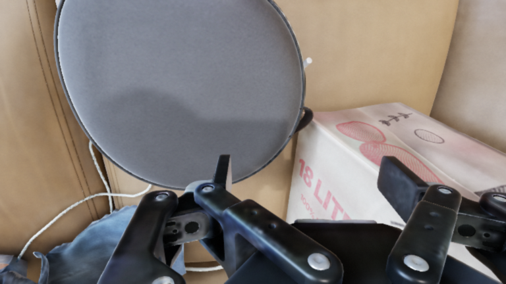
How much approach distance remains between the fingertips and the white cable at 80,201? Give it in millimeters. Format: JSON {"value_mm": 184}
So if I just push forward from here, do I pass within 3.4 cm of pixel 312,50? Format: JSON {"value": false}
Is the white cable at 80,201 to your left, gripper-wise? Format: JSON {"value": true}
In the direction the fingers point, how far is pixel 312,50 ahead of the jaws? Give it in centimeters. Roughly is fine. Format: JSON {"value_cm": 24}
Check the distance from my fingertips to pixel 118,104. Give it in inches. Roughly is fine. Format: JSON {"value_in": 7}
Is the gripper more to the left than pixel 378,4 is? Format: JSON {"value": true}
